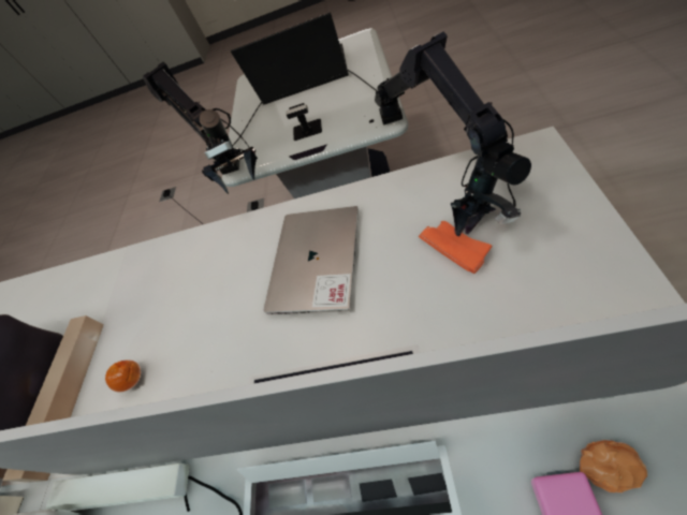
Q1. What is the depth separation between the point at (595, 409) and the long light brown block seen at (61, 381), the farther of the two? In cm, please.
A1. 28.0 cm

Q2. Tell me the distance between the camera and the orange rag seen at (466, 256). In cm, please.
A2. 82.8 cm

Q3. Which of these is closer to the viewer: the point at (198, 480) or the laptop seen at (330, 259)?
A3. the point at (198, 480)

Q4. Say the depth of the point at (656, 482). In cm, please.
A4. 56.1 cm

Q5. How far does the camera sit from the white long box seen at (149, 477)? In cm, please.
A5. 73.2 cm

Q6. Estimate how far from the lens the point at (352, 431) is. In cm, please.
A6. 67.0 cm

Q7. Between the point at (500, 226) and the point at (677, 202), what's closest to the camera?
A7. the point at (500, 226)

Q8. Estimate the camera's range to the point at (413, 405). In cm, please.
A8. 55.0 cm

